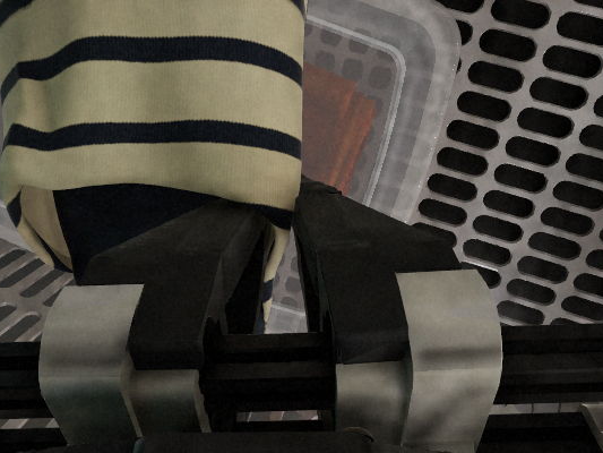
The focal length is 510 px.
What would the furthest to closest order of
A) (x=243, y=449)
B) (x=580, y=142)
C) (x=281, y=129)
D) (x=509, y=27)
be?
(x=580, y=142) > (x=509, y=27) > (x=281, y=129) > (x=243, y=449)

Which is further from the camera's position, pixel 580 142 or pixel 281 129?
pixel 580 142

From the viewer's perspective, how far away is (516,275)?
0.28 m

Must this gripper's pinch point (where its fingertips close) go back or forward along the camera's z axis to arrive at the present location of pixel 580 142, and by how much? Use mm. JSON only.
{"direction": "forward", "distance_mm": 90}

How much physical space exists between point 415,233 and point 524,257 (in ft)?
0.68

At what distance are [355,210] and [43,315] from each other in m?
0.23

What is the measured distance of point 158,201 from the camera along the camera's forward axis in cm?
18.2

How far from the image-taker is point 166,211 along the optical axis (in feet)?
0.60

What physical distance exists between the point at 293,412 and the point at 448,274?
0.974ft

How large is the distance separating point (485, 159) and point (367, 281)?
0.19 m

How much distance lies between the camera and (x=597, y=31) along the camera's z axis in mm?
234

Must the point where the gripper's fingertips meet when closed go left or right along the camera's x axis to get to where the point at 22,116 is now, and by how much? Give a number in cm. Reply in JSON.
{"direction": "left", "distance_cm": 6.4}

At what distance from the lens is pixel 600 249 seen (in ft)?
0.89

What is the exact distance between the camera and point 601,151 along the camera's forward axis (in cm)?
24.4

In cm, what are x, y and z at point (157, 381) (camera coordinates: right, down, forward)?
(-2.3, 2.5, 8.2)

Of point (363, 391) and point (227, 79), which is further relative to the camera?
point (227, 79)

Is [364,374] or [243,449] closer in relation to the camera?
[243,449]

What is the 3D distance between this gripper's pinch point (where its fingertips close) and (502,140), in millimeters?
140

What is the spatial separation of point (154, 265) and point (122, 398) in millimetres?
24

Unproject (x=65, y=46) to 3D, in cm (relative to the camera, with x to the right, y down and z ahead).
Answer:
(-5.7, -4.3, 12.2)

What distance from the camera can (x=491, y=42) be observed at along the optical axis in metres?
0.24

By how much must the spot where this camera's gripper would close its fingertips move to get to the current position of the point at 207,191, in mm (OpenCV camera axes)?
(-15, 4, -42)

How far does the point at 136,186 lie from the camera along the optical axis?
0.598 ft

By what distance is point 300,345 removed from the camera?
0.09 m

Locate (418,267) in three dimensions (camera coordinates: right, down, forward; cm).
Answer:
(2.0, 0.7, 9.0)

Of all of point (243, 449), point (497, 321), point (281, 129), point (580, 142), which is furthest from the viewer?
point (580, 142)

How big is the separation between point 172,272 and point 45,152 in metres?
0.06
